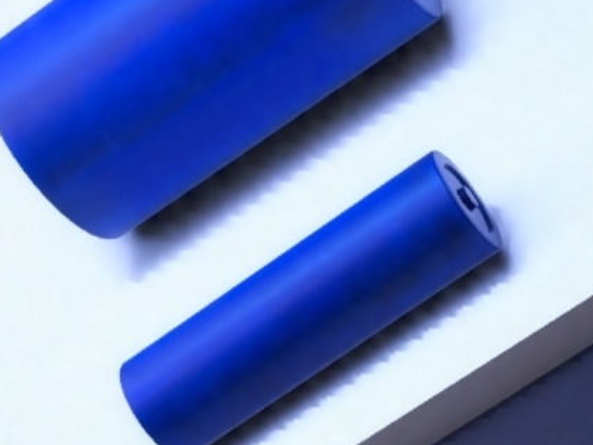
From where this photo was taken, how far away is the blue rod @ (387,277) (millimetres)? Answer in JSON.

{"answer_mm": 291}

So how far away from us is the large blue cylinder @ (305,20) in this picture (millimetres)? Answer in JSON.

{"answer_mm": 320}

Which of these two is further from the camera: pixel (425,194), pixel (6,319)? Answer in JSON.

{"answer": "pixel (6,319)"}

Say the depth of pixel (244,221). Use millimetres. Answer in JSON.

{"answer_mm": 335}

